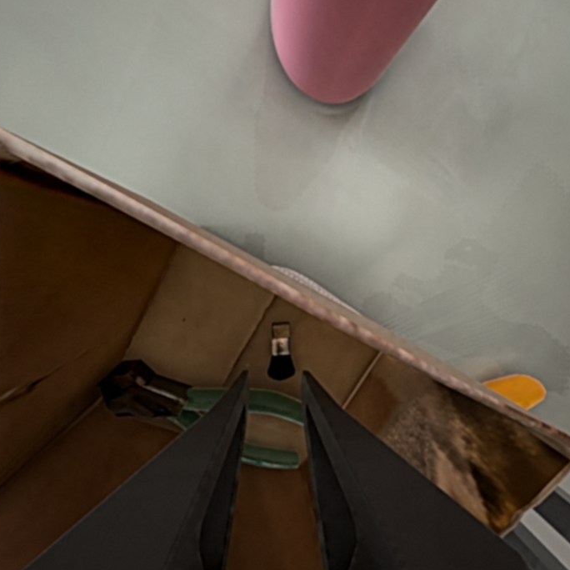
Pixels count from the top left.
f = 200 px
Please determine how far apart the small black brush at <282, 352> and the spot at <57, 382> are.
Roughly 4.1 inches in a straight line.
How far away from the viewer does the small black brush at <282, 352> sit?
It's roughly 5.0 inches from the lens.
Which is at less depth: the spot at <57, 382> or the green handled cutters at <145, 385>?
Pretty sure it's the spot at <57, 382>.
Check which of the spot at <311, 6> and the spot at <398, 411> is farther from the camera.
The spot at <398, 411> is farther.
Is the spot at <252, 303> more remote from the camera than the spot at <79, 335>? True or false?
True
